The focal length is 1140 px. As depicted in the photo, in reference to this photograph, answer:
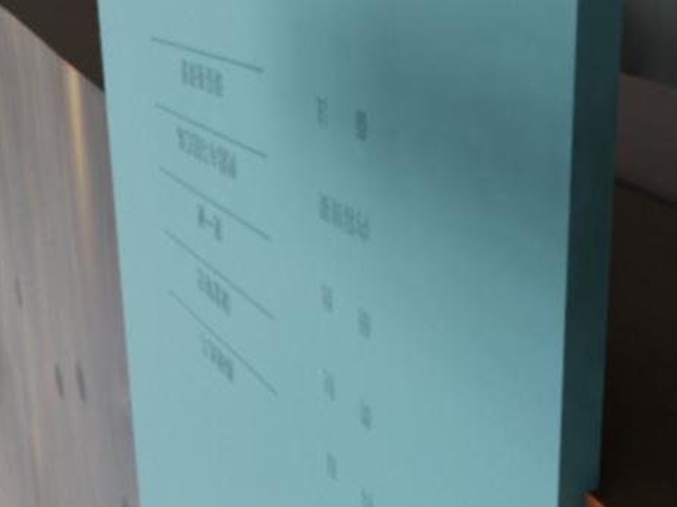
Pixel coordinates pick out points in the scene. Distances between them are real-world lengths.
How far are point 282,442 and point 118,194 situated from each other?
11.9cm

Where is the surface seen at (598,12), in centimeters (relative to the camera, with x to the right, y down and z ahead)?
(2.5, -2.3, 11.2)

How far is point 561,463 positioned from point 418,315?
34 millimetres

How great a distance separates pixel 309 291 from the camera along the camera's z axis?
18.6cm

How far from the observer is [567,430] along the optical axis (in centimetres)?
12.3

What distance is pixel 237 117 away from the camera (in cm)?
20.7

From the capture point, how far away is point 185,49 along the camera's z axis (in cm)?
23.1

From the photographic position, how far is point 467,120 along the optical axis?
0.133 m

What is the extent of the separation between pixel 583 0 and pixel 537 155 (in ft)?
0.056

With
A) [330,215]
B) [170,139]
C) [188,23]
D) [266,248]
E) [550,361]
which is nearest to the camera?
[550,361]

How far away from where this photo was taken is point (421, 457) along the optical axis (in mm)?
156

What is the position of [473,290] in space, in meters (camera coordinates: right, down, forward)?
(0.016, 0.004, 0.137)

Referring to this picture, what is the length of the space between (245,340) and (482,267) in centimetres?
9.5

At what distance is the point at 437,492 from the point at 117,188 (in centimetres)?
17.7

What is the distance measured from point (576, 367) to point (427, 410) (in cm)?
3.5

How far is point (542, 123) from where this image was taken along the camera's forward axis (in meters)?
0.119

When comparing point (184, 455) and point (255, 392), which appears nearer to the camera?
point (255, 392)

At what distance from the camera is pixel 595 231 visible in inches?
4.66

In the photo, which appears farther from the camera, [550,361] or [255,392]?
[255,392]

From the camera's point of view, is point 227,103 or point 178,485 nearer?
point 227,103

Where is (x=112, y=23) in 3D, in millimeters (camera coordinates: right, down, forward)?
(-56, -57, 285)

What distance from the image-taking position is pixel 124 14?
0.273 meters

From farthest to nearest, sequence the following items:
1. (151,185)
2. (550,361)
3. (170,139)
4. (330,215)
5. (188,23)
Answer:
(151,185) → (170,139) → (188,23) → (330,215) → (550,361)
